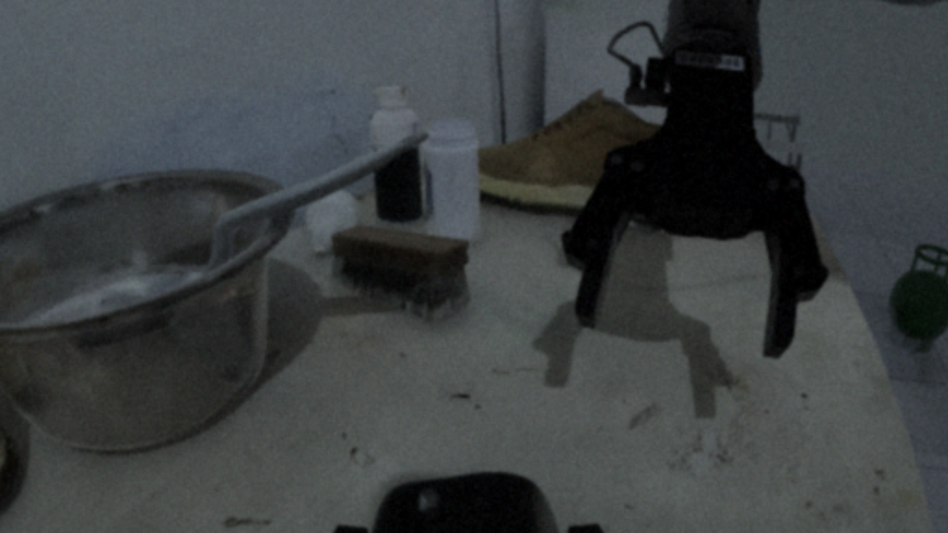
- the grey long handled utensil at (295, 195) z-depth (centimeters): 23.5
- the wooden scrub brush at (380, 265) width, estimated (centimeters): 5.2
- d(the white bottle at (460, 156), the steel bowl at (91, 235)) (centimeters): 29.0
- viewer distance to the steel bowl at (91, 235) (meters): 0.290
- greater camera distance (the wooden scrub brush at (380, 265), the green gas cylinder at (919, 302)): green gas cylinder
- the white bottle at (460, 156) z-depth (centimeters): 42.0
